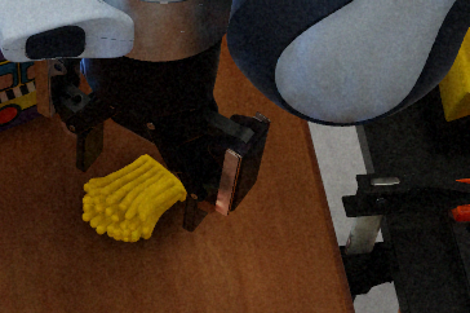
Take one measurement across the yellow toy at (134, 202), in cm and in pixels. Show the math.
Physical size ~ 4.3 cm
Edges: (105, 176), (156, 223)
Apparent size = sqrt((156 - 105)**2 + (223 - 176)**2) = 69 px
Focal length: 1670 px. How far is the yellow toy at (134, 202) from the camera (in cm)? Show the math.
Depth = focal length * physical size / apparent size = 1670 * 4.3 / 69 = 104.1 cm
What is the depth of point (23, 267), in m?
1.024
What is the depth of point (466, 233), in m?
1.101
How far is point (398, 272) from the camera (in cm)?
109.8
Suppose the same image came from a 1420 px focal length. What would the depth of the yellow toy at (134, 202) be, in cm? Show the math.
Depth = focal length * physical size / apparent size = 1420 * 4.3 / 69 = 88.5 cm
